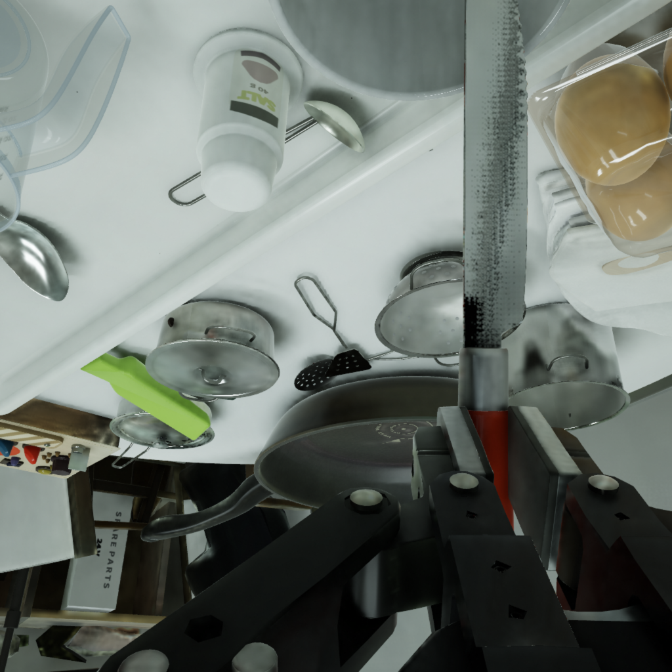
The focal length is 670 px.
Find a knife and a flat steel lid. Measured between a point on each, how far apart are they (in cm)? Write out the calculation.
Knife: at (502, 198), depth ≈ 16.6 cm
Flat steel lid: at (226, 371), depth ≈ 50.7 cm
Difference across the image ≈ 13.9 cm
Depth difference = 50.7 - 16.6 = 34.1 cm
Distance = √(difference across the image² + depth difference²) = √(13.9² + 34.1²) = 36.8 cm
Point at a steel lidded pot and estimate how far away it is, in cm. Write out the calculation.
Location: (245, 333)
Edge pixels: (164, 317), (274, 346)
Size in the image = √((274 - 164)² + (346 - 317)²) = 114 px
Physical size ≈ 8.4 cm
Depth = focal length · physical size / size in the image = 670 · 8.4 / 114 = 49.4 cm
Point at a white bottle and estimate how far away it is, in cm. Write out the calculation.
Location: (258, 96)
Edge pixels: (246, 29), (253, 209)
Size in the image = √((253 - 246)² + (209 - 29)²) = 180 px
Physical size ≈ 8.0 cm
Depth = focal length · physical size / size in the image = 670 · 8.0 / 180 = 29.8 cm
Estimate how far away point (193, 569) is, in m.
1.696
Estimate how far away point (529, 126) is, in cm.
34.6
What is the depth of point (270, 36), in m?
0.293
